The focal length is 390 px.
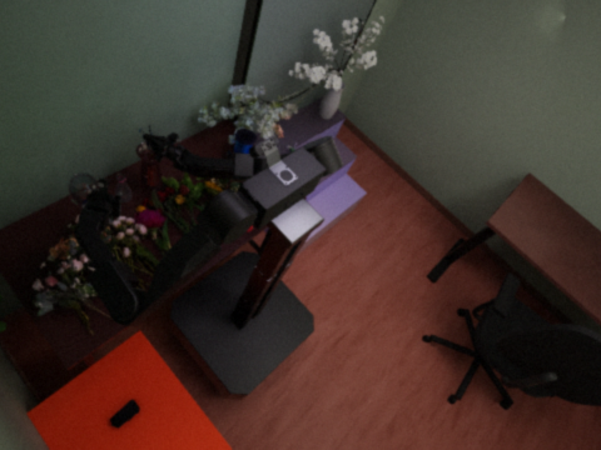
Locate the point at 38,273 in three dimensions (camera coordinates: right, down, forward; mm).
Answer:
(-959, 177, 1374)

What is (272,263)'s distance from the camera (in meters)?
1.366

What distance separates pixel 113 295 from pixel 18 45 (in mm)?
714

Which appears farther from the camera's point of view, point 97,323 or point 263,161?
point 263,161

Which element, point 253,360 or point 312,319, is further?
point 312,319

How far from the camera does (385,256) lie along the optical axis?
9.272ft

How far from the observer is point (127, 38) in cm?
123.1

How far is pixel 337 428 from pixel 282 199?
1.597 m

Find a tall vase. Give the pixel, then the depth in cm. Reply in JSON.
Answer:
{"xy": [324, 108], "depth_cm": 240.4}

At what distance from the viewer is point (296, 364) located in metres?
2.261

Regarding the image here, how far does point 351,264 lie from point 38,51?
2.119 m

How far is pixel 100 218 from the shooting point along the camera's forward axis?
1135 mm

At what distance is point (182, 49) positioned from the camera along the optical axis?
144.4 cm

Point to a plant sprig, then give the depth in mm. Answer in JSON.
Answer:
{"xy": [46, 303], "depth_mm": 1280}

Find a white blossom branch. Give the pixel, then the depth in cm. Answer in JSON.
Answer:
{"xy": [314, 71], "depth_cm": 179.8}

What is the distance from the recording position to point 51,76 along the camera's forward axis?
1.134 metres

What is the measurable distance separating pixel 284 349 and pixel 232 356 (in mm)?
278

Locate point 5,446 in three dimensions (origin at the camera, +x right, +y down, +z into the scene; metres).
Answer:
(-0.811, 0.612, 1.028)

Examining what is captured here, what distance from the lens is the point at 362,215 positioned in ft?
9.699

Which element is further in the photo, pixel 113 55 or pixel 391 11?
pixel 391 11
